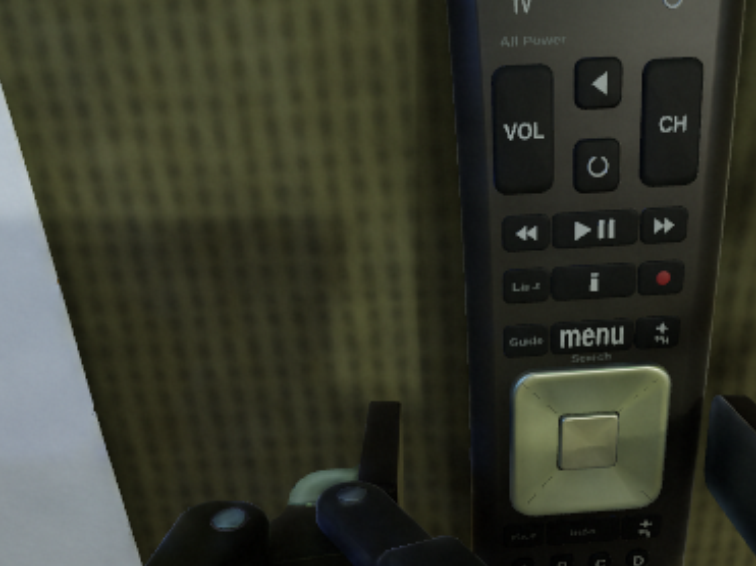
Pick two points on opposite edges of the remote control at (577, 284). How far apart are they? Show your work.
Actual size ≈ 5.2 cm
Opposite edges: (464, 289), (717, 279)
Size in pixels = √((717 - 464)² + (289 - 279)²) = 253 px
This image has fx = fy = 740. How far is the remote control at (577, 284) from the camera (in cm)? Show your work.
Distance = focal length × actual size / size in pixels = 740 × 5.2 / 253 = 15.2 cm
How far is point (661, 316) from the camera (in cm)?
15.0
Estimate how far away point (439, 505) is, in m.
0.192
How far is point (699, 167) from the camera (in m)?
0.142
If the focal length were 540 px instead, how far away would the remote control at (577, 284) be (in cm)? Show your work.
Distance = focal length × actual size / size in pixels = 540 × 5.2 / 253 = 11.1 cm
